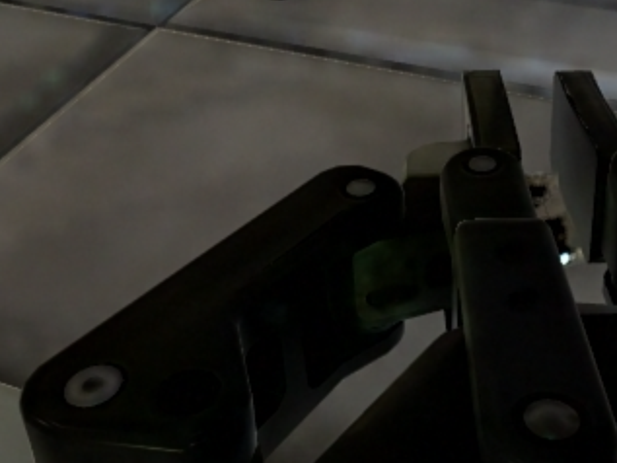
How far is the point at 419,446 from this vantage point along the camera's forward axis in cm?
8.8

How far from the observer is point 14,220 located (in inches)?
9.95

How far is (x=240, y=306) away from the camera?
105 millimetres

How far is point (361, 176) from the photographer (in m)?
0.128

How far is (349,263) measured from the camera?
127 millimetres

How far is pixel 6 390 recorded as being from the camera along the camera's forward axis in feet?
0.644

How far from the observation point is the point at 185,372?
0.095 meters

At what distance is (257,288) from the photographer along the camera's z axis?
0.108 metres

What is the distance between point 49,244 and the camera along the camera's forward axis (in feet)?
0.802

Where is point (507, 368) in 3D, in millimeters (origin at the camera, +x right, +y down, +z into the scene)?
(19, 13, 84)

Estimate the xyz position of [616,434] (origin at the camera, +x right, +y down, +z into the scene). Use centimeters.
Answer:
(2.7, 1.8, 7.7)

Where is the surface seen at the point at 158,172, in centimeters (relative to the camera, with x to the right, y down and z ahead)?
(-4.2, -1.8, 26.2)
